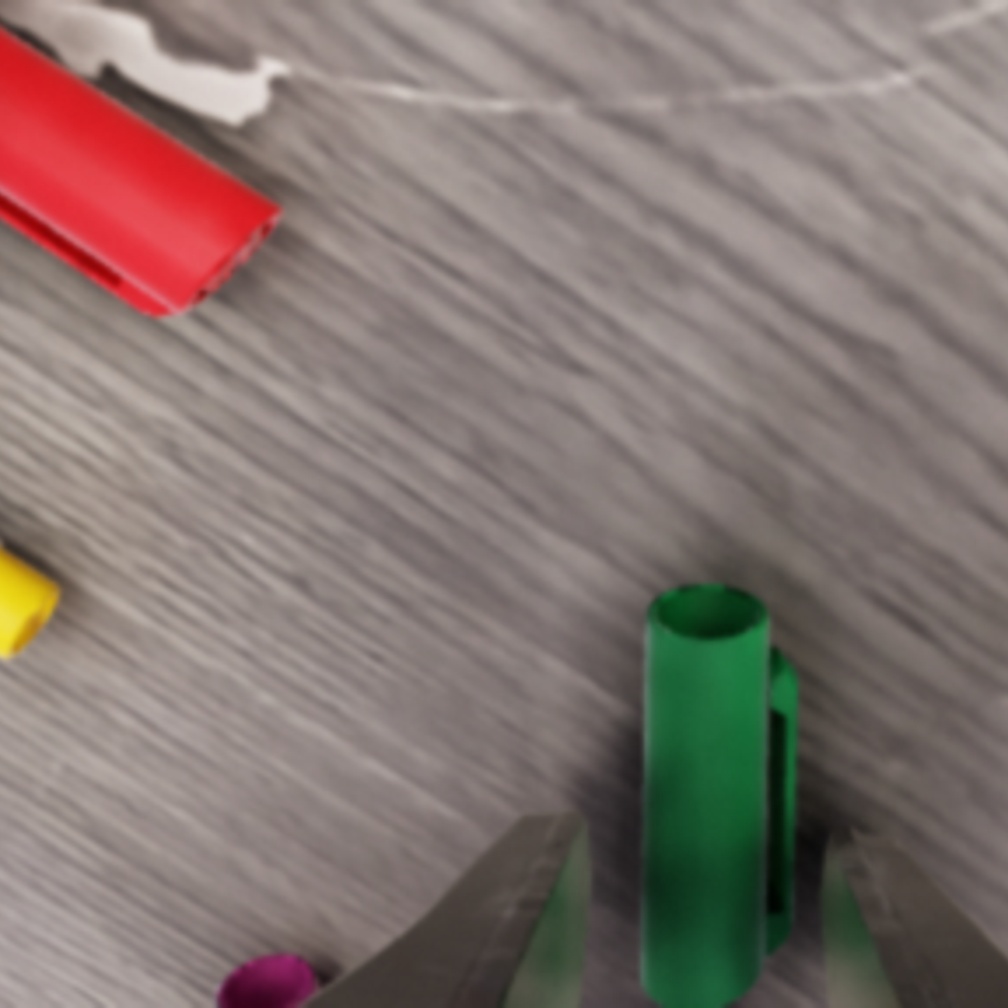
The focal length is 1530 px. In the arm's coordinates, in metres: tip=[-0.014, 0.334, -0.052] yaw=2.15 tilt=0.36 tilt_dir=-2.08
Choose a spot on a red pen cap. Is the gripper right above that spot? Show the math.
Red pen cap: pixel (120, 232)
Spot straight below the gripper: (718, 760)
Gap right in the image ≈ -0.047 m
Gap up in the image ≈ 0.052 m
Image right, in the arm's axes = (cos(yaw), sin(yaw)) = (cos(2.15), sin(2.15)) = (-0.547, 0.837)
Image up, in the arm's axes = (-sin(yaw), cos(yaw)) = (-0.837, -0.547)
Move = gap right × image right + gap up × image up = -0.047 × (-0.547, 0.837) + 0.052 × (-0.837, -0.547) = (-0.018, -0.068) m
Goal = tip + move = (-0.014, 0.334) + (-0.018, -0.068) = (-0.032, 0.266) m
Distance to move = √((-0.018)² + (-0.068)²) = 0.070 m
Lined up (within 0.02 m)? 0.070 ≥ 0.02, so no
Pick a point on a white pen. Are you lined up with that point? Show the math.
White pen: pixel (15, 603)
Spot straight below the gripper: (718, 760)
Gap right in the image ≈ -0.067 m
Gap up in the image ≈ 0.013 m
Image right, in the arm's axes = (cos(yaw), sin(yaw)) = (cos(2.15), sin(2.15)) = (-0.547, 0.837)
Image up, in the arm's axes = (-sin(yaw), cos(yaw)) = (-0.837, -0.547)
Move = gap right × image right + gap up × image up = -0.067 × (-0.547, 0.837) + 0.013 × (-0.837, -0.547) = (0.026, -0.063) m
Goal = tip + move = (-0.014, 0.334) + (0.026, -0.063) = (0.012, 0.271) m
Distance to move = √(0.026² + (-0.063)²) = 0.068 m
Lined up (within 0.02 m)? 0.068 ≥ 0.02, so no
